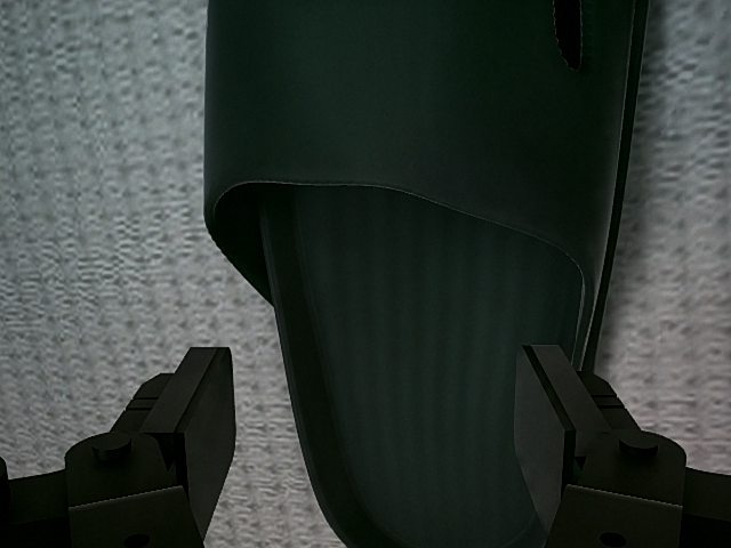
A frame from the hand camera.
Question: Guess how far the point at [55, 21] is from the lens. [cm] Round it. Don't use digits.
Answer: Thirty centimetres.

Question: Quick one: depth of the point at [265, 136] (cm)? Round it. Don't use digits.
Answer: Twenty centimetres.

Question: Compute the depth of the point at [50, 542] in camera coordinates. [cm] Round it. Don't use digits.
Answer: Eleven centimetres.

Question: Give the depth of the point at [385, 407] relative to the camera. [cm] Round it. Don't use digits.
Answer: Twenty-eight centimetres.

